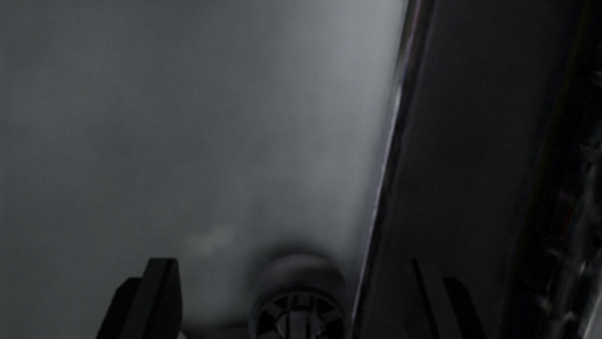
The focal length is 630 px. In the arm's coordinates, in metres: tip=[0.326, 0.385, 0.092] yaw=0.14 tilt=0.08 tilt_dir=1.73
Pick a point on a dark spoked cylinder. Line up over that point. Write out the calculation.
Dark spoked cylinder: at (263, 312)
Spot straight below the gripper: (295, 203)
Offset right in the picture ≈ -0.012 m
Offset up in the picture ≈ -0.040 m
Picture right, in the arm's axes = (cos(yaw), sin(yaw)) = (cos(0.14), sin(0.14)) = (0.990, 0.140)
Picture up, in the arm's axes = (-sin(yaw), cos(yaw)) = (-0.140, 0.990)
Move = offset right × picture right + offset up × picture up = -0.012 × (0.990, 0.140) + (-0.040) × (-0.140, 0.990) = (-0.006, -0.041) m
New position = tip + move = (0.326, 0.385) + (-0.006, -0.041) = (0.320, 0.344) m
Distance to move = √((-0.006)² + (-0.041)²) = 0.041 m
Lined up before the move (within 0.02 m)? 0.041 ≥ 0.02, so no
